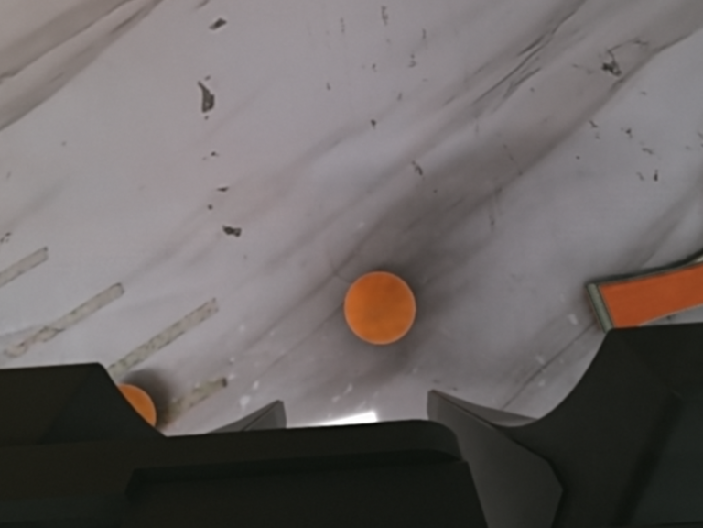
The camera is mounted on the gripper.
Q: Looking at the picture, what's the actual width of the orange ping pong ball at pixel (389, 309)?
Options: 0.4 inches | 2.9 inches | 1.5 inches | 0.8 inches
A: 1.5 inches
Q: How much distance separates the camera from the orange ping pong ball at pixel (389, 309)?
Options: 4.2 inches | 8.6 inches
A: 8.6 inches
